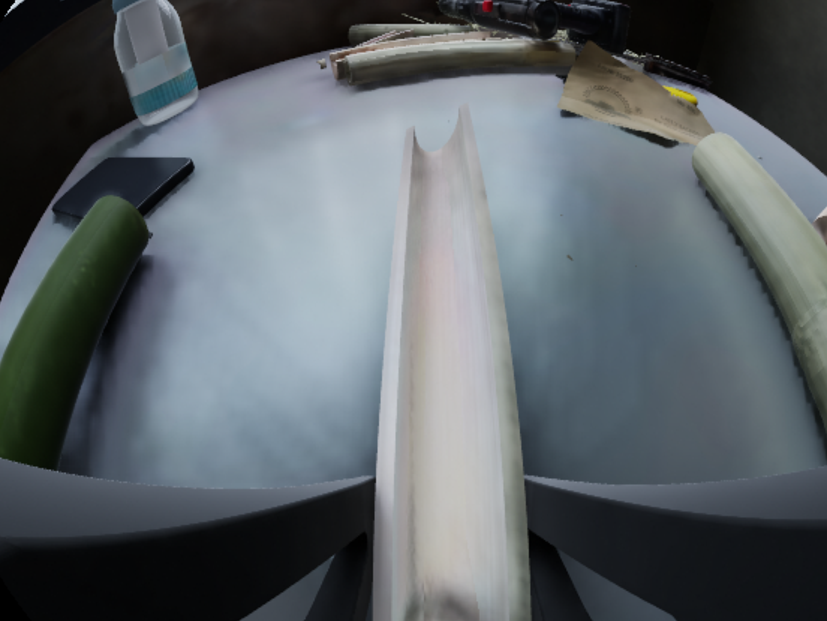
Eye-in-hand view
Prompt: State whether the tan sandpaper sheet at pixel (612, 89) appears left or right of the gripper.
Response: Should be right.

Prompt: State whether the pale bamboo tube at pixel (818, 300) appears left or right of the gripper.
Response: Should be right.

Prompt: State whether the pale bamboo stick at pixel (505, 53) appears left or right of the gripper.
Response: Should be right.

Prompt: State whether the black cordless drill at pixel (535, 24) appears left or right of the gripper.
Response: Should be right.

